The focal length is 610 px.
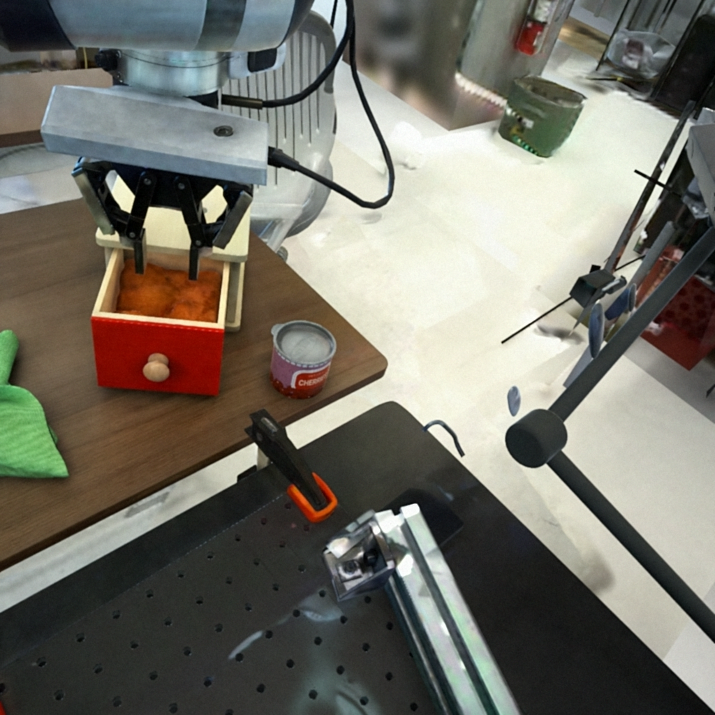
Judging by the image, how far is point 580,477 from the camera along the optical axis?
0.433 metres

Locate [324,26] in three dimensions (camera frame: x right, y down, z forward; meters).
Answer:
(-0.054, -0.535, 0.992)

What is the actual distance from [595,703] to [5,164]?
7.296ft

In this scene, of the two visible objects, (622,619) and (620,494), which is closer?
(622,619)

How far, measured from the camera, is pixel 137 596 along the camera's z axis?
0.439 meters

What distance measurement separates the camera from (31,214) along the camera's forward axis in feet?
2.541

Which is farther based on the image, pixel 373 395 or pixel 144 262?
pixel 373 395

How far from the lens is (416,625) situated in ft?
1.433

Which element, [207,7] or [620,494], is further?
[620,494]

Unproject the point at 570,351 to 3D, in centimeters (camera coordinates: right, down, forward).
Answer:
(69.6, -1.9, 200.2)

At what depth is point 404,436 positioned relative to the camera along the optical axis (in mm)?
614

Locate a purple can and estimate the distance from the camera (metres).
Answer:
(283, 381), 0.638 metres

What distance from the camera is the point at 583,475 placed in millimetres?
435

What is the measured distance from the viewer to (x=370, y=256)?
6.944 feet

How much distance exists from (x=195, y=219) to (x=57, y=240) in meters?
0.342

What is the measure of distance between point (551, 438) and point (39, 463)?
0.406 metres

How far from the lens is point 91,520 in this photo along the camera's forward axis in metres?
0.516

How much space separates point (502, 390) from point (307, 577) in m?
1.399
